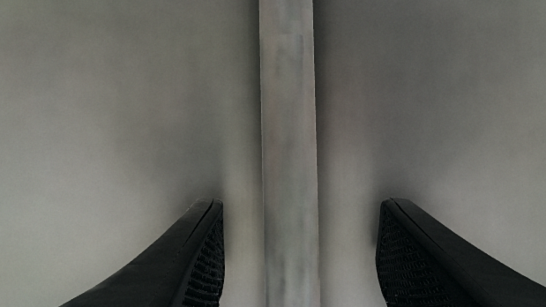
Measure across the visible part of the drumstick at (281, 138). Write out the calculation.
True size ≈ 1.4 cm
Opposite edges: (262, 139), (315, 137)
Apparent size = √((315 - 262)² + (139 - 137)²) = 53 px
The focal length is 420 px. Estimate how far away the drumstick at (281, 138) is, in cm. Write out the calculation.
Distance from the camera = focal length × true size / apparent size = 420 × 1.4 / 53 = 11.1 cm
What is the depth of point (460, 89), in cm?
12.2
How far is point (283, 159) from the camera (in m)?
0.102
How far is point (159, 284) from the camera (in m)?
0.065
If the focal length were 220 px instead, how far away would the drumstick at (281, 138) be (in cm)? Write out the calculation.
Distance from the camera = focal length × true size / apparent size = 220 × 1.4 / 53 = 5.8 cm
